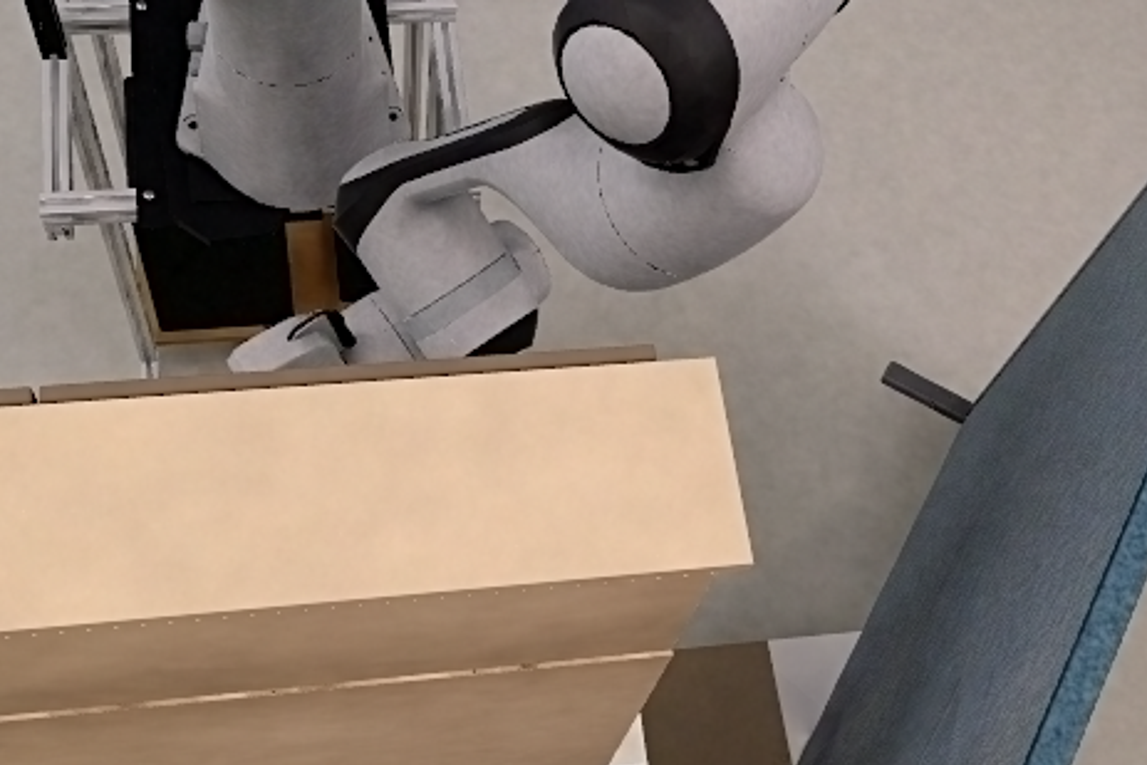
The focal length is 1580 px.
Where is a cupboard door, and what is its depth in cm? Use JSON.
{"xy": [70, 392], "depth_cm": 73.3}
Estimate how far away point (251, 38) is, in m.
1.086
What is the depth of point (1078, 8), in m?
2.350
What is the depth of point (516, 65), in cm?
219.6
